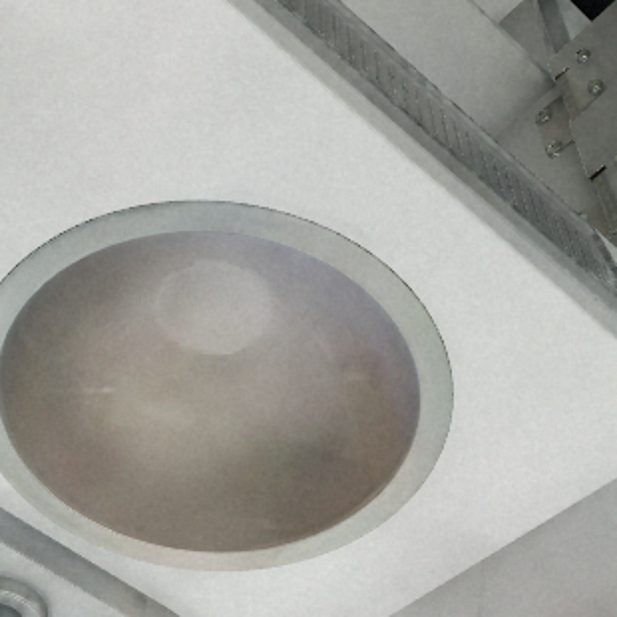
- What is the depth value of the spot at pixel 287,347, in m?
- 0.472 m.
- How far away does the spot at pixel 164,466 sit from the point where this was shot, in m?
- 0.477 m.
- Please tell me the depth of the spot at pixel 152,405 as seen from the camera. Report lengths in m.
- 0.478 m.
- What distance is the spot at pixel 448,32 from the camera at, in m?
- 0.626 m.
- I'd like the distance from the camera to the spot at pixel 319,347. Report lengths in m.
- 0.466 m.
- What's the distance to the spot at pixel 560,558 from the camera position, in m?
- 0.436 m.
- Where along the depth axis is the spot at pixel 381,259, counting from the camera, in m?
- 0.384 m.
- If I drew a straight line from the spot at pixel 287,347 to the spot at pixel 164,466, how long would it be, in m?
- 0.067 m.
